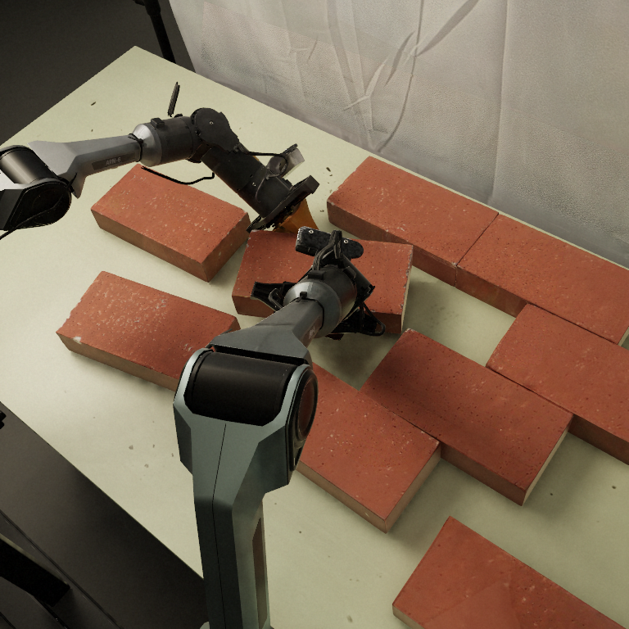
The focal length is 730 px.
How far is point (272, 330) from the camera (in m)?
0.593
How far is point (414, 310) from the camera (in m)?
1.057
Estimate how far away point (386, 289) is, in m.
0.996
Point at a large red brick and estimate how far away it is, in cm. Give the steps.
Pixel: (353, 426)
Edge pixels: (325, 491), (380, 404)
Size in pixels = √((380 - 325)² + (491 - 404)²) = 103 px
Actual size ≈ 12.7 cm
Depth = focal length · actual size / size in pixels = 730 · 12.7 / 103 = 90.0 cm
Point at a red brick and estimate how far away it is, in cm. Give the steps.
Pixel: (457, 414)
Edge pixels: (382, 360), (549, 461)
Size in pixels = √((549 - 382)² + (461 - 360)²) = 195 px
Actual size ≈ 23.9 cm
Depth = focal length · actual size / size in pixels = 730 · 23.9 / 195 = 89.5 cm
